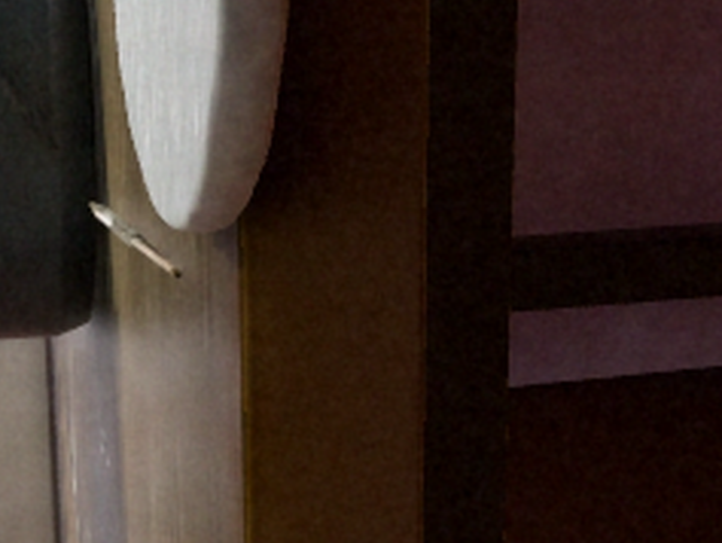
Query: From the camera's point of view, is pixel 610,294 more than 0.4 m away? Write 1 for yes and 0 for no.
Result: 1
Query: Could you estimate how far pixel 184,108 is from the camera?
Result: approx. 0.169 m
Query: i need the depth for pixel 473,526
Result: approx. 0.273 m
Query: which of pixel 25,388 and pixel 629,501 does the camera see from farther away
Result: pixel 629,501
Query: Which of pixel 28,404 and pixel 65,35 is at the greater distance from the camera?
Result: pixel 28,404
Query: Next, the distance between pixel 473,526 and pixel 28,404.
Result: approx. 0.363 m
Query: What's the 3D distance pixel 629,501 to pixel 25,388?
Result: approx. 0.408 m
